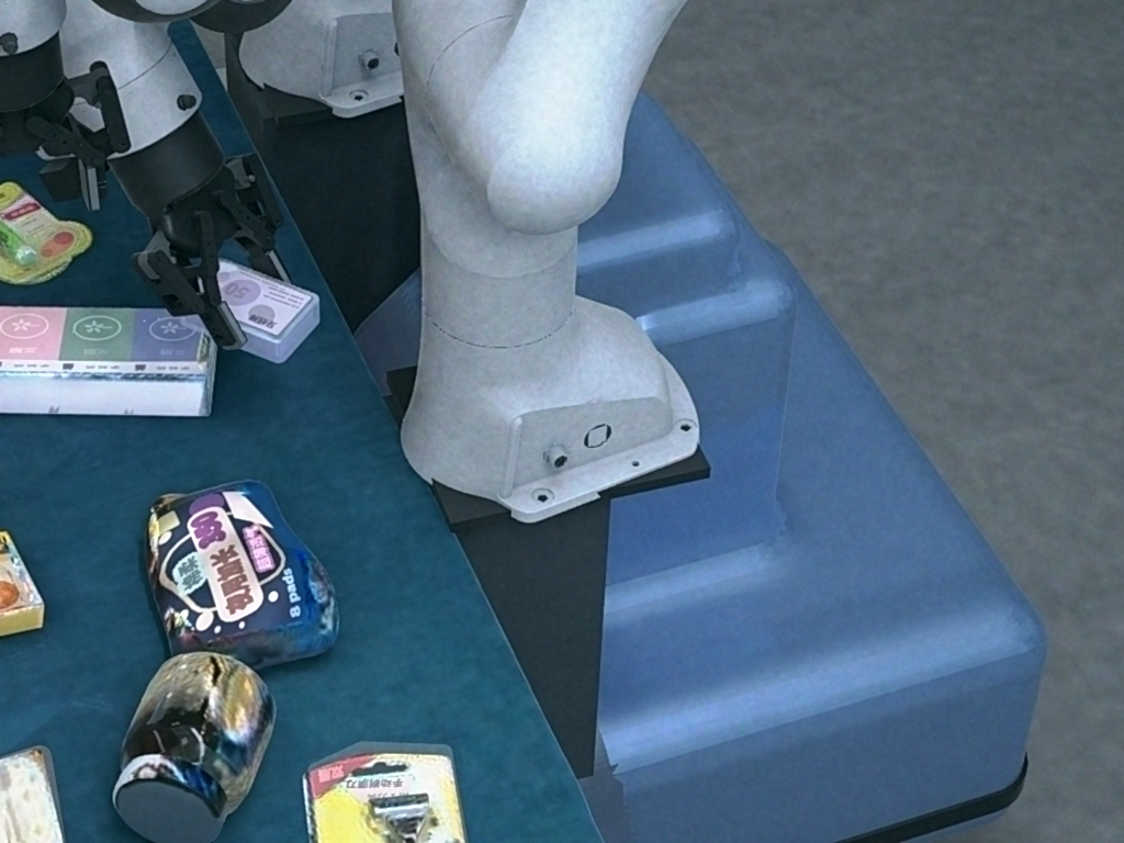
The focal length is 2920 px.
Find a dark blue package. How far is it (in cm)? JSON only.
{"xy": [223, 596], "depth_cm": 203.1}
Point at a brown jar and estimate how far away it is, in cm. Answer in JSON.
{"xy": [198, 700], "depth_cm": 189.5}
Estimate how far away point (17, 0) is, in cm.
174.9
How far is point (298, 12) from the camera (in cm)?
244.7
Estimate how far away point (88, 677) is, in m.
2.022
